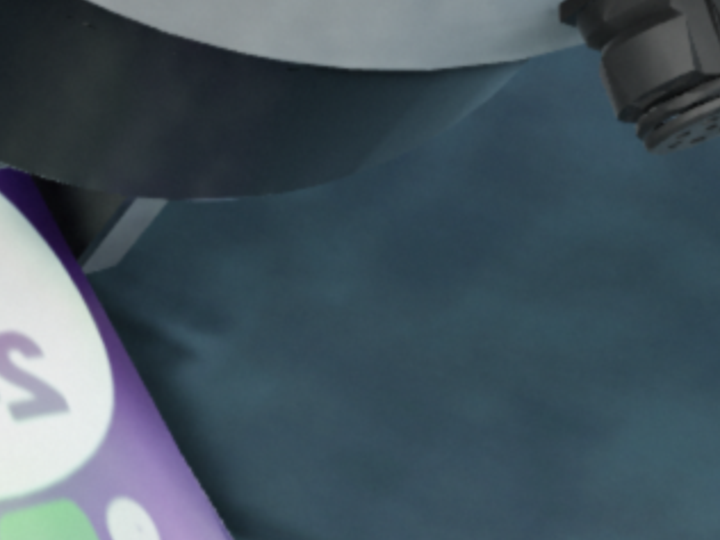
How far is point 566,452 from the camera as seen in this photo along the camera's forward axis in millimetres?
418

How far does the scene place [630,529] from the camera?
0.411 metres

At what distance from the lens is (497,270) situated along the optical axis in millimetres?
435

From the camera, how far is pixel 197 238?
0.435 meters

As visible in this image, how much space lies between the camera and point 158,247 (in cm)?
43.4

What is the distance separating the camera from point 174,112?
27.0 centimetres

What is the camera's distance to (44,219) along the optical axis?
1.351 ft

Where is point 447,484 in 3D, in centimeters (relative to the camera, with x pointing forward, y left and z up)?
(41.3, -0.9, -2.2)

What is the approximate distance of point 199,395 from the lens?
41.9cm

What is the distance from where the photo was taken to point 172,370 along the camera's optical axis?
1.382ft
